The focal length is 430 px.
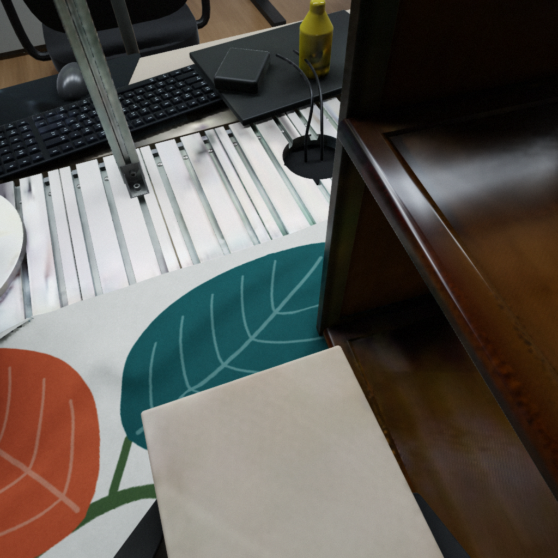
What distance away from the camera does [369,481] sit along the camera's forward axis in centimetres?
8.8

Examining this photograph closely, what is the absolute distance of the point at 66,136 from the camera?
2.200 ft

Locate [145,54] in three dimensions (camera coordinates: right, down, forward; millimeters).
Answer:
(-407, -687, 1324)

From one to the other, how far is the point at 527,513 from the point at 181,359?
0.344m

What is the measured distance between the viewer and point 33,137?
0.675 metres

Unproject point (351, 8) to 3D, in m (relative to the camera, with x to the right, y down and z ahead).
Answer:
(0.036, -0.133, 0.213)

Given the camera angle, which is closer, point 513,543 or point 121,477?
point 513,543

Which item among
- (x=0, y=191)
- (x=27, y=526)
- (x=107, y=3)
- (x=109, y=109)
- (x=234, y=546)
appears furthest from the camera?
(x=107, y=3)

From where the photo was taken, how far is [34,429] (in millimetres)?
417

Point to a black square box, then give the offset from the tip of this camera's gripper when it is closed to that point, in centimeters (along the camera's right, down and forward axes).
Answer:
[252, 70], offset (-4.5, -40.4, 60.1)

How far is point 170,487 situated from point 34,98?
0.869 m

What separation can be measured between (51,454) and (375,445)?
41.3 cm

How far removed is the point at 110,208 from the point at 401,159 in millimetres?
484

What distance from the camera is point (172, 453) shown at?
3.60 inches

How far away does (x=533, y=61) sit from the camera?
10.37 inches

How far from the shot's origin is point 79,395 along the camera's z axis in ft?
1.433

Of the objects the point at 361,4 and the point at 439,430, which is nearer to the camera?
the point at 361,4

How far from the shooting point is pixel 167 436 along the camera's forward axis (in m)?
0.093
